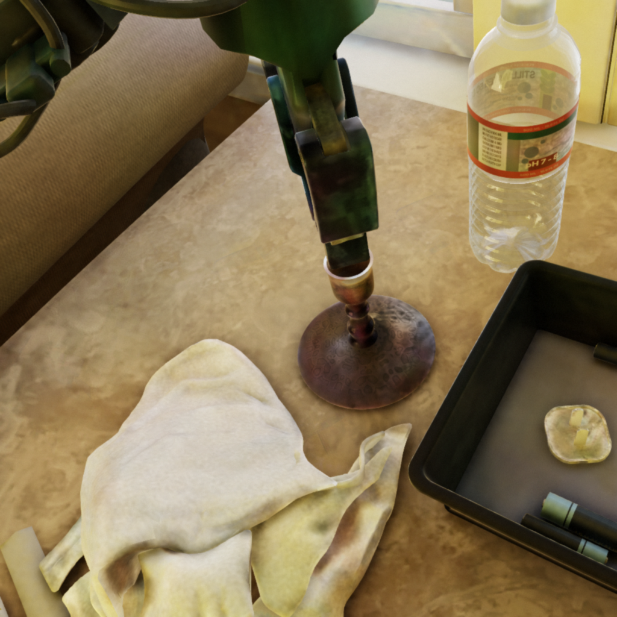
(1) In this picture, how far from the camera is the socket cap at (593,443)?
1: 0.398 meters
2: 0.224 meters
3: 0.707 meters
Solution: 1
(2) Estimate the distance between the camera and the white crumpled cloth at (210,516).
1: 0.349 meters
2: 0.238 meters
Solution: 1
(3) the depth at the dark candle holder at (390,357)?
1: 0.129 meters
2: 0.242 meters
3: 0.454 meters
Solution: 3
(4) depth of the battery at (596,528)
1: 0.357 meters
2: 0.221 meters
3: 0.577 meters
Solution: 1
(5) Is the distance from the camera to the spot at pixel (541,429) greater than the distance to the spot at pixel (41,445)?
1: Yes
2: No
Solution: 2
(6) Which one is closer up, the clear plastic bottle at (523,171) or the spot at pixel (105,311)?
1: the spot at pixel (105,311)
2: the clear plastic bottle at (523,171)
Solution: 2
